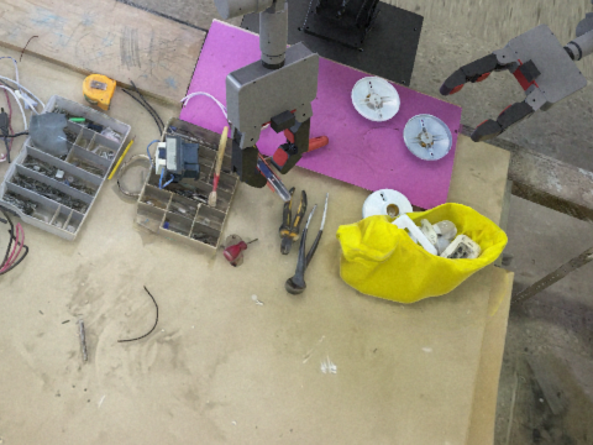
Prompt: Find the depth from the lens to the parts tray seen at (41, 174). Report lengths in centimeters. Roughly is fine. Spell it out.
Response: One hundred sixty-one centimetres

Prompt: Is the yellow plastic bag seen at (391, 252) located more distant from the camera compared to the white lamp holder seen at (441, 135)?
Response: No

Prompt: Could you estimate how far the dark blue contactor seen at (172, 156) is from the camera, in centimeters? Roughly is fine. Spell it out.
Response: One hundred sixty-three centimetres

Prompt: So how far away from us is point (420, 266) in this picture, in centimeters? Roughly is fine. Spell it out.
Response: One hundred sixty-five centimetres

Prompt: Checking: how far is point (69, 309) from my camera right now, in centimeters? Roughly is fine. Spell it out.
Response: One hundred fifty-six centimetres

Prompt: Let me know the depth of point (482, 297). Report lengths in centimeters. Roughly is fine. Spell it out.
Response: One hundred seventy-nine centimetres

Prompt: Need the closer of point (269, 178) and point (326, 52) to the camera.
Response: Point (269, 178)

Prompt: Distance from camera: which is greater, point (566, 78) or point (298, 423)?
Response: Point (566, 78)

